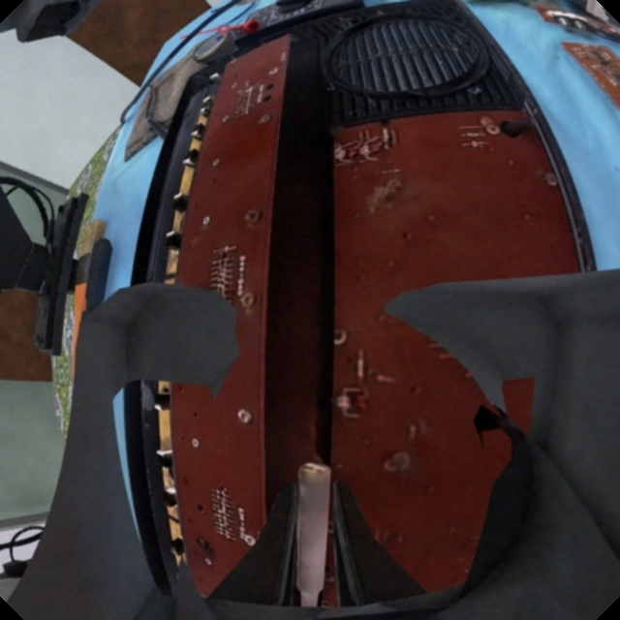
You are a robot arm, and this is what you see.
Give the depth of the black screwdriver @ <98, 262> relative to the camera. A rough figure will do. 19 cm
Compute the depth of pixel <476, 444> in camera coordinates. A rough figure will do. 8 cm
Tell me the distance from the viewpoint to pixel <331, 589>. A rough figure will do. 9 cm
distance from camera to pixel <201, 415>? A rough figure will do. 11 cm
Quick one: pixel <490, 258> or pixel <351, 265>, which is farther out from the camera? pixel <351, 265>
